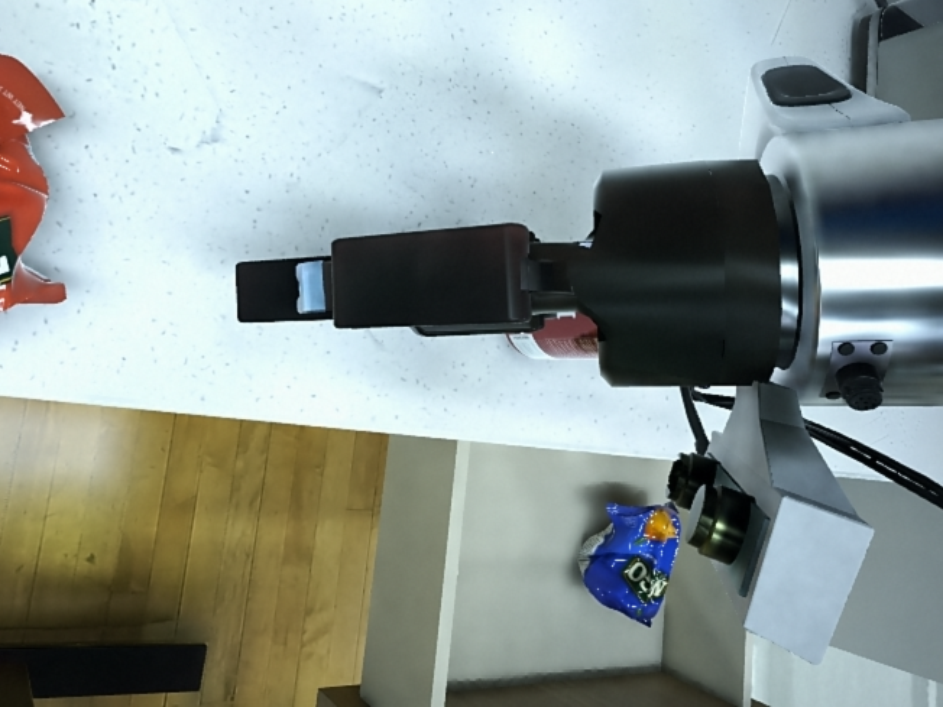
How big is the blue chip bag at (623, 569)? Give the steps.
True size ≈ 10.9 cm
Endpoints: (606, 607), (655, 504)
Size in pixels = √((655 - 606)² + (607 - 504)²) = 114 px
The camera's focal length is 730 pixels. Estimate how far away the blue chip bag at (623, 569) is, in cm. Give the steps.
Distance = focal length × true size / size in pixels = 730 × 10.9 / 114 = 69.8 cm
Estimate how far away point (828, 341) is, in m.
0.200
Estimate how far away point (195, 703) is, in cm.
121.3
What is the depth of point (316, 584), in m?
1.332
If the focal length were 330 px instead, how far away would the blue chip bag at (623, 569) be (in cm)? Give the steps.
Distance = focal length × true size / size in pixels = 330 × 10.9 / 114 = 31.6 cm
